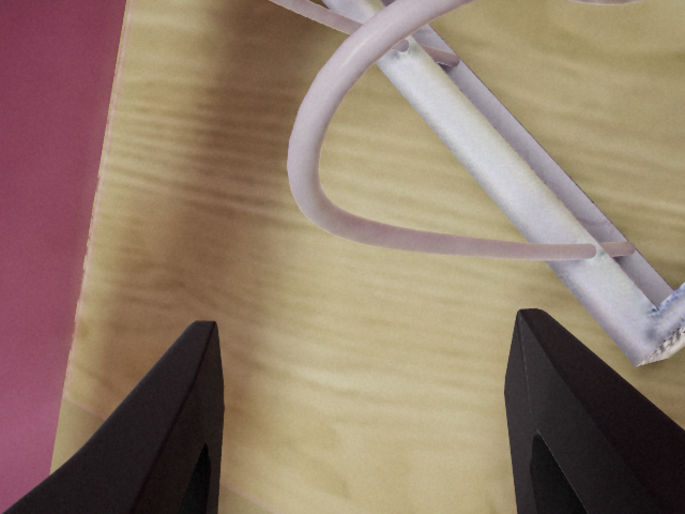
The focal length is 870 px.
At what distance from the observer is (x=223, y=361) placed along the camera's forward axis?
15.30 inches

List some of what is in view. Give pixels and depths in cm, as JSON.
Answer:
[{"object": "wire rack", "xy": [416, 61], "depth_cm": 29.1}]

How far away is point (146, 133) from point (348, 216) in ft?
0.98

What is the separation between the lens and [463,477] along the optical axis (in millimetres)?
319

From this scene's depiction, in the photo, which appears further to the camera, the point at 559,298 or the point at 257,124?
the point at 257,124

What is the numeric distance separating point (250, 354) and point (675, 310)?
193mm

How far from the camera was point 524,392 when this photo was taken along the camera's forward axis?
9.9 cm

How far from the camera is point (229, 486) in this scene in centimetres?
38.4

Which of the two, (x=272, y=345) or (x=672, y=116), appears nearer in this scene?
(x=672, y=116)

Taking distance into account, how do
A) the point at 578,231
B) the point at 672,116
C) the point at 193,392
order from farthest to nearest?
the point at 672,116 > the point at 578,231 > the point at 193,392

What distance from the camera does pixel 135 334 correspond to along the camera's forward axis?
42.2cm

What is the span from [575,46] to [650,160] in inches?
1.89

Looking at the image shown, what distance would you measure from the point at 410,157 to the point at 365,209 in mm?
28

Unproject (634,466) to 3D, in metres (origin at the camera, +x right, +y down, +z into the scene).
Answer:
(0.023, 0.016, 0.068)

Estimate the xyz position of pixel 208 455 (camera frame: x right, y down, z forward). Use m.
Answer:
(-0.015, 0.023, 0.098)

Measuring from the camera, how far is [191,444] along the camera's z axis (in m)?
0.09

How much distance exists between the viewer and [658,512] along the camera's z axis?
63mm

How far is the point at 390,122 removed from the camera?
0.34 meters
